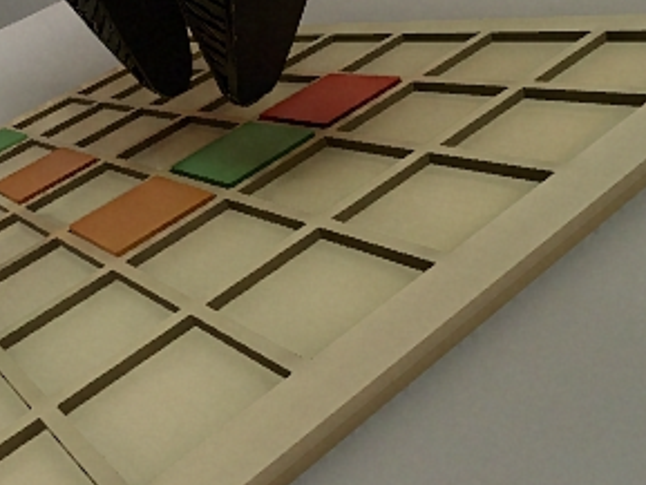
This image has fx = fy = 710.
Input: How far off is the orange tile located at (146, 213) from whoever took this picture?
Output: About 149mm.
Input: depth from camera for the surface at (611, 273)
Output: About 107mm.
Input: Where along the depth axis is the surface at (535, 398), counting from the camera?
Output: About 90mm.
